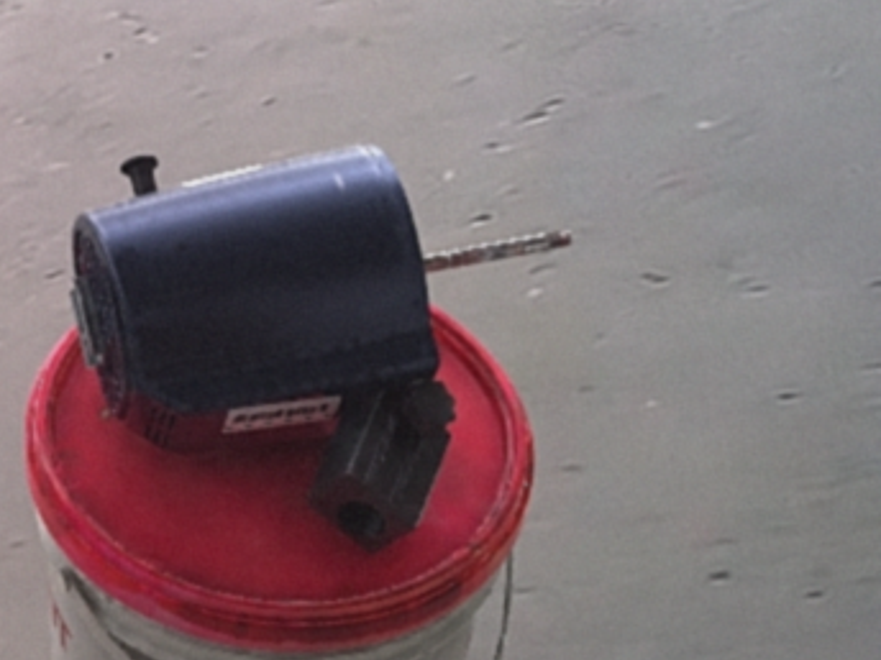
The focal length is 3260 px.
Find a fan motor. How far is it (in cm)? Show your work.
Position in the image: (405, 423)
Opposite edges: (350, 539), (417, 381)
Size in pixels = sqrt((417 - 350)**2 + (539 - 381)**2) = 172 px
Actual size ~ 7.4 cm
Distance from the camera = focal length * actual size / size in pixels = 3260 * 7.4 / 172 = 140.3 cm
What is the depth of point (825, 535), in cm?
176.0
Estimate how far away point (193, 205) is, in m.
1.41
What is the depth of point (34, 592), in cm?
171.2
